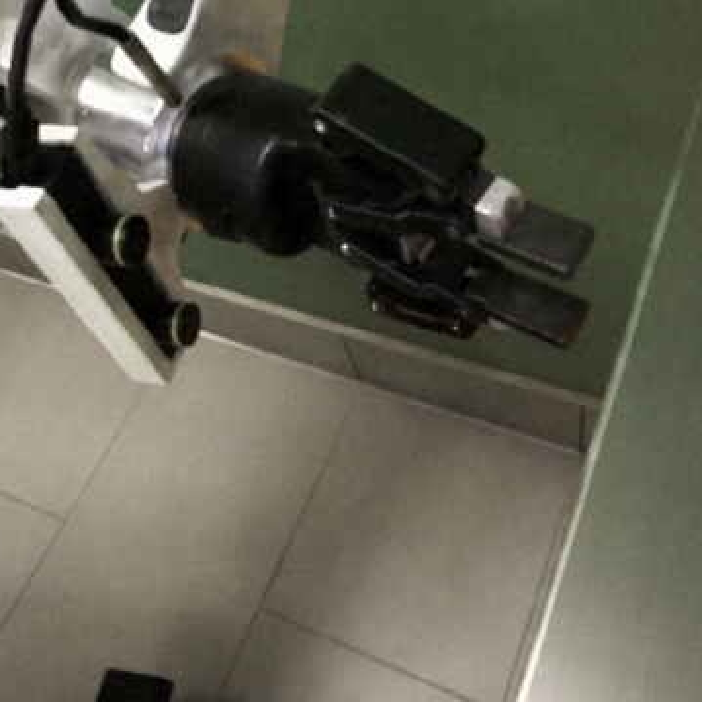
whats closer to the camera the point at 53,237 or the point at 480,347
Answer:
Out of the point at 53,237 and the point at 480,347, closest to the camera is the point at 53,237.
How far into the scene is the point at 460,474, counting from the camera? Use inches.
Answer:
The point at 460,474 lies at roughly 43.8 inches from the camera.
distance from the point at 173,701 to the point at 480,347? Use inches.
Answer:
The distance of the point at 173,701 from the point at 480,347 is about 21.3 inches.
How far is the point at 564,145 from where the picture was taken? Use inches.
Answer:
The distance from the camera to the point at 564,145 is 24.7 inches.
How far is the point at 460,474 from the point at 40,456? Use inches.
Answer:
The estimated distance from the point at 40,456 to the point at 460,474 is 23.3 inches.
